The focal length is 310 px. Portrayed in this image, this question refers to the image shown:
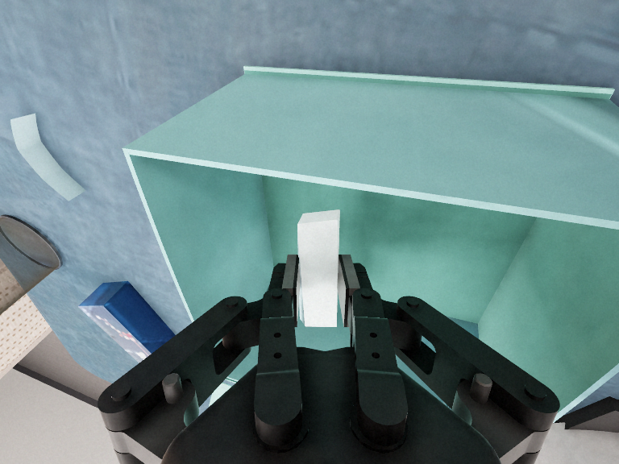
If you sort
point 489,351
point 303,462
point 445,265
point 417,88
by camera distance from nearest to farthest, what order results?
point 303,462 → point 489,351 → point 417,88 → point 445,265

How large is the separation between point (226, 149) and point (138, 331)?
13.76 inches

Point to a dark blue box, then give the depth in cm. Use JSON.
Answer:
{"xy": [123, 306], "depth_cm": 35.1}

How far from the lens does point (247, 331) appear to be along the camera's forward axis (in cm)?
12.8

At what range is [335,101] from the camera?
0.424 feet

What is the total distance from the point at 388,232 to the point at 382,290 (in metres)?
0.056

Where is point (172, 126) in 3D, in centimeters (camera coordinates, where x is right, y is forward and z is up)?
(-5.1, 11.4, 3.9)

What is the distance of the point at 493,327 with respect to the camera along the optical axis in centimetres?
19.3

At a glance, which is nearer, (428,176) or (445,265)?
(428,176)

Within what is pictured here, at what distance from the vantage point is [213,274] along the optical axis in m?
0.168

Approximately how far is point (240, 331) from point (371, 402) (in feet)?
0.215

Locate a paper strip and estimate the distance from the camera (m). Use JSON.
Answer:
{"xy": [47, 167], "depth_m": 0.256}

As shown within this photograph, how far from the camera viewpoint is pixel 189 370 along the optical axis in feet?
0.338

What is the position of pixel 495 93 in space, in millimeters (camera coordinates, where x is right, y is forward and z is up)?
(80, 132, 59)

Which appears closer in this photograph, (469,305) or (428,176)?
(428,176)

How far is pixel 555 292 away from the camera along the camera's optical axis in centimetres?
13.2

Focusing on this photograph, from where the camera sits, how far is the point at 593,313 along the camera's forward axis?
10.7 centimetres

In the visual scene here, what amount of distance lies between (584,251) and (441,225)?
7.2cm

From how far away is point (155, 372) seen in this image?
9.5 centimetres
